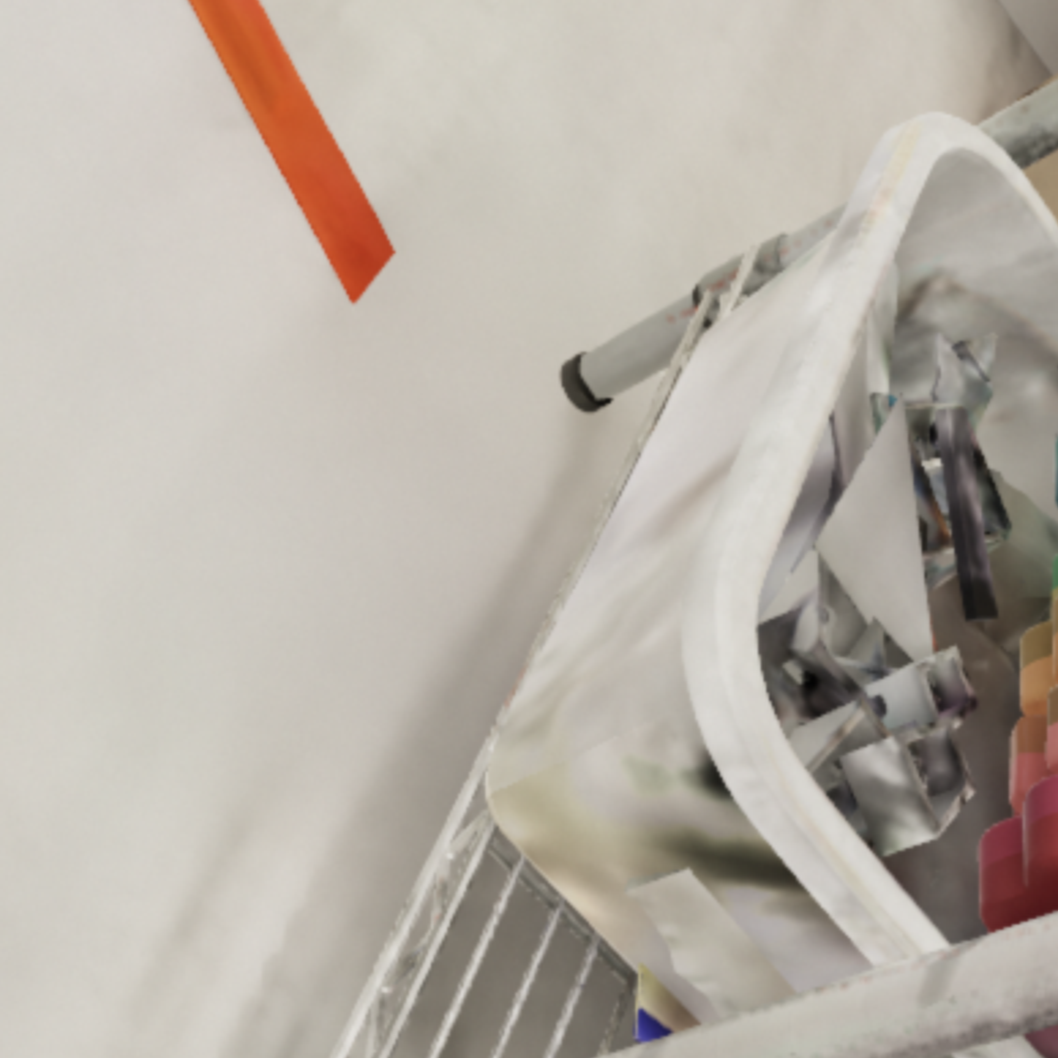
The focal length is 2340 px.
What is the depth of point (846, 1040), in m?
0.580
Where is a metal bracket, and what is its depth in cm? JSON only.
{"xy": [882, 789], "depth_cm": 70.5}
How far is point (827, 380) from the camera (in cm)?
76.2
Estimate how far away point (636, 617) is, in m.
0.762
